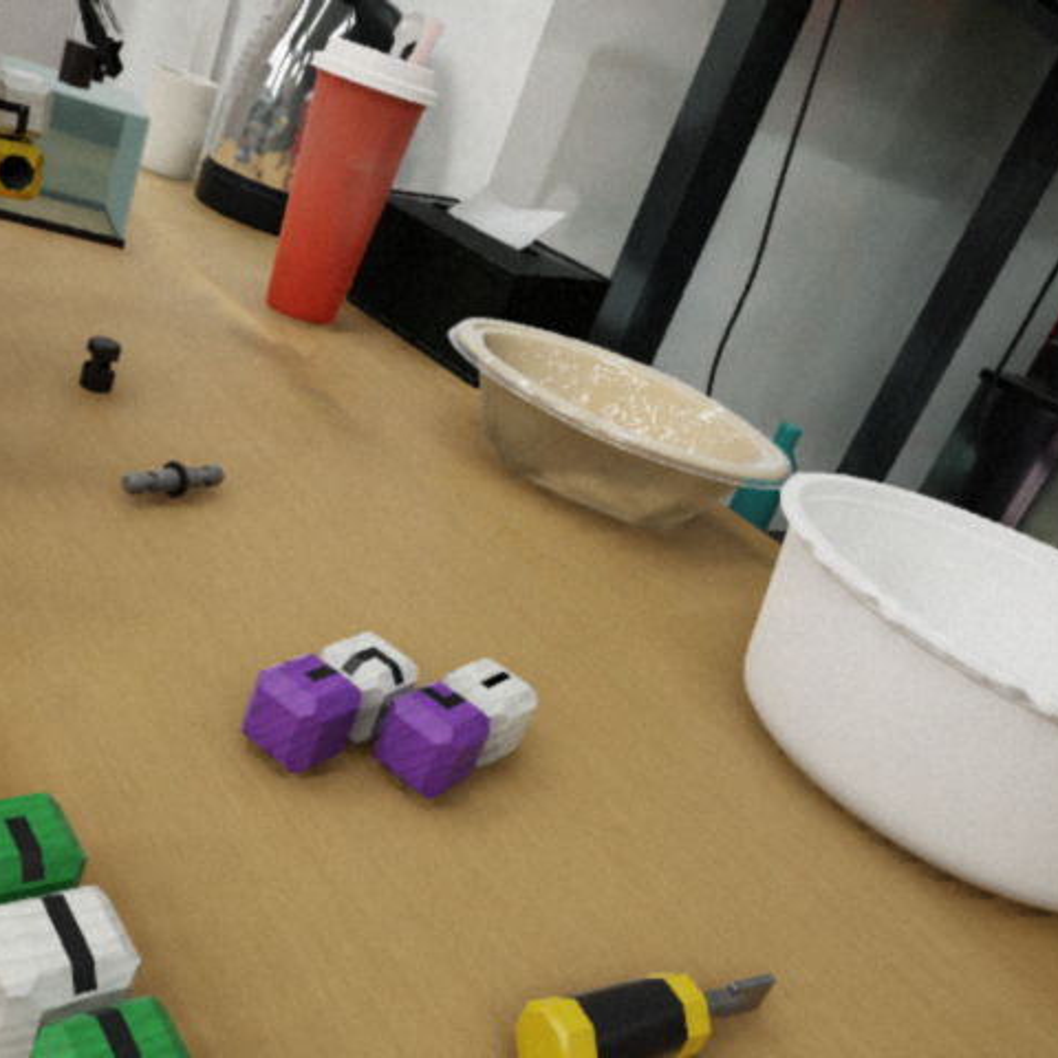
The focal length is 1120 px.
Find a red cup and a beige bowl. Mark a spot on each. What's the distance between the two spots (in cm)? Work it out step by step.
Red cup: pixel (371, 135), depth ≈ 76.4 cm
Beige bowl: pixel (682, 444), depth ≈ 71.6 cm
Difference across the image ≈ 29.3 cm
Depth difference = 76.4 − 71.6 = 4.8 cm
Straight-line distance = √(difference across the image² + depth difference²) = √(29.3² + 4.8²) = 29.7 cm
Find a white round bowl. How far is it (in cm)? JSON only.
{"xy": [913, 651], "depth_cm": 41.6}
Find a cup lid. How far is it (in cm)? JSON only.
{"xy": [366, 73], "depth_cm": 74.0}
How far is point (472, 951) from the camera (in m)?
0.32
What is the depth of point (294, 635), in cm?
43.3
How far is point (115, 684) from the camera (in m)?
0.37
